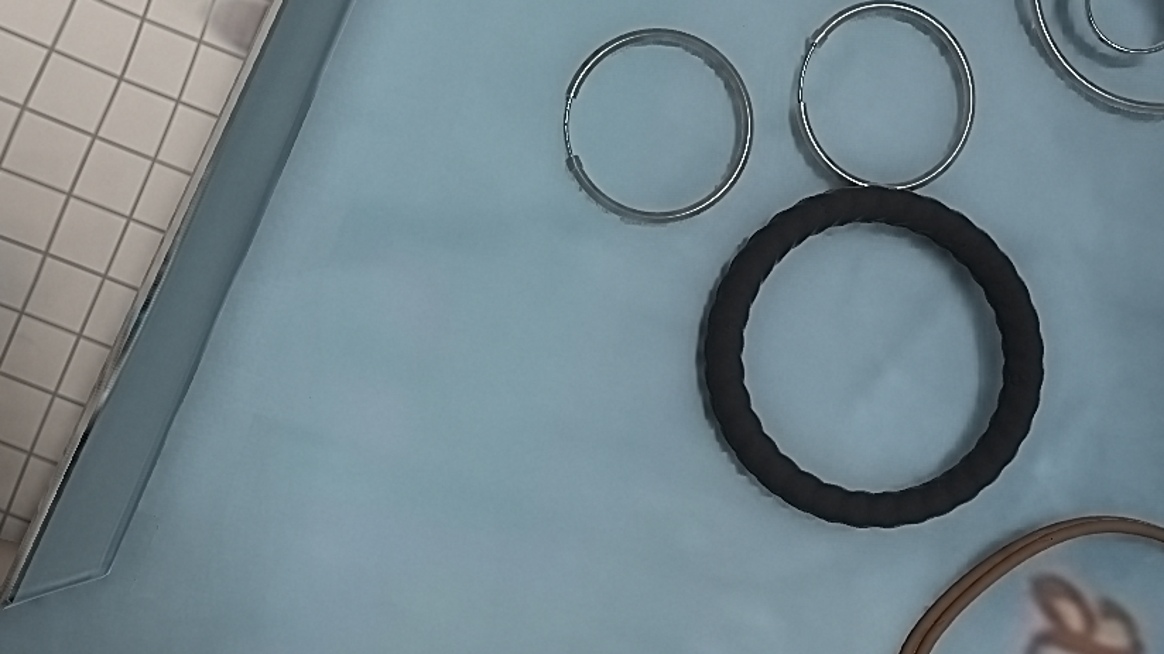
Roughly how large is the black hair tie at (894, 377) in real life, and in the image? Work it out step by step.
Actual size ≈ 5.5 cm
Edges: (752, 235), (996, 480)
Apparent size = √((996 − 752)² + (480 − 235)²) = 346 px
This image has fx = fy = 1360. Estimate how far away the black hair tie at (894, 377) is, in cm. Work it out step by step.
Distance from the camera = focal length × actual size ÷ apparent size = 1360 × 5.5 ÷ 346 = 21.6 cm
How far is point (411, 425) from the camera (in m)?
0.217
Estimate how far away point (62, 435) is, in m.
0.208
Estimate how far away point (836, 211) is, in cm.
21.4
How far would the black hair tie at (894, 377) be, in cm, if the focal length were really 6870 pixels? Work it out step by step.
Distance from the camera = focal length × actual size ÷ apparent size = 6870 × 5.5 ÷ 346 = 109.2 cm
